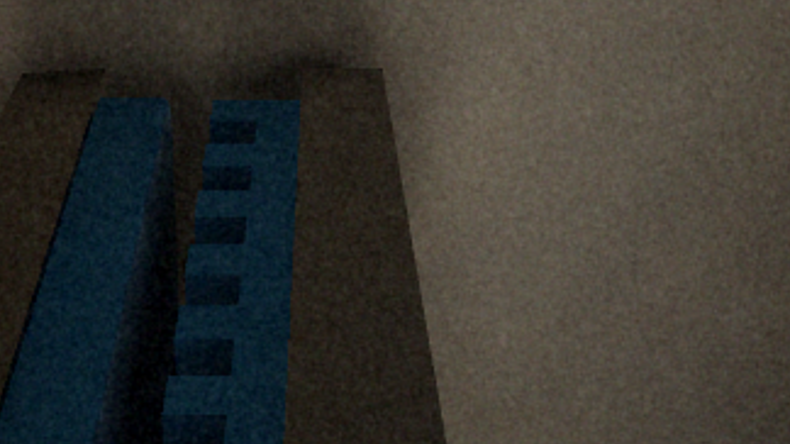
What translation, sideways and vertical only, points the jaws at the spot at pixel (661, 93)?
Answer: Needs 2.2 cm to the right and 0.5 cm up to point at the spot at pixel (661, 93).
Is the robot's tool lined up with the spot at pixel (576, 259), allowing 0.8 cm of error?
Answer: No
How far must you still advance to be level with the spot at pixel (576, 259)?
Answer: Around 0.7 cm forward.
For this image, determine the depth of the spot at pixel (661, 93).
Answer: It's 7.8 cm away.
